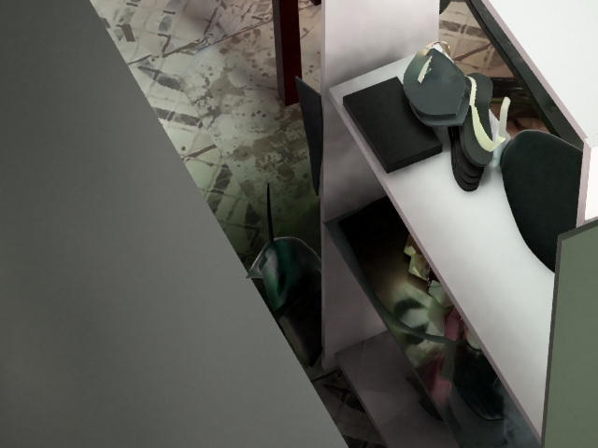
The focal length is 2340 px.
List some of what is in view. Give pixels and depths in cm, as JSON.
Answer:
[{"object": "cream strip", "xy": [484, 141], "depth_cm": 368.0}, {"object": "dark green curved shell", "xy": [294, 267], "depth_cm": 441.1}, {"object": "black rectangular slab", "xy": [377, 123], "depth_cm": 374.0}]

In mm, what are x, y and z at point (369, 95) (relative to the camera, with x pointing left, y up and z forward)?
(-114, 208, 3778)

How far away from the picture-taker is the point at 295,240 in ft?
14.506

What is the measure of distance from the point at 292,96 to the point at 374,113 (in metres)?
1.113

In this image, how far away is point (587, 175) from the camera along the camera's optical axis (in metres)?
2.838

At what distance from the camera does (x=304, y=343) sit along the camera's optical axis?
4.404 meters

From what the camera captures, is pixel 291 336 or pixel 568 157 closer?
pixel 568 157

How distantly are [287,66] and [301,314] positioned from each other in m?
0.605

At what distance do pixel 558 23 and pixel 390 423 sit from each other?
5.019ft

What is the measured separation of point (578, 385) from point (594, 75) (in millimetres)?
506

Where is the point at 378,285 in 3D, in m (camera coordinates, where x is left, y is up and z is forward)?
(-0.136, -0.104, 3.982)

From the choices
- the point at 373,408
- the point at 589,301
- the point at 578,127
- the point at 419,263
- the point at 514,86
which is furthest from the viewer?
the point at 514,86

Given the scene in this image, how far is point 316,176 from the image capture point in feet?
13.103

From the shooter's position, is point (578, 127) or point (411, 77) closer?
point (578, 127)

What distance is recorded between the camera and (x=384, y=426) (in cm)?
430.8

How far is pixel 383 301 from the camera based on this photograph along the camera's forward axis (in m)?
3.968

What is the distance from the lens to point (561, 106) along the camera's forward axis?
2850 mm

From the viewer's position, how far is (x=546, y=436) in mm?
3239
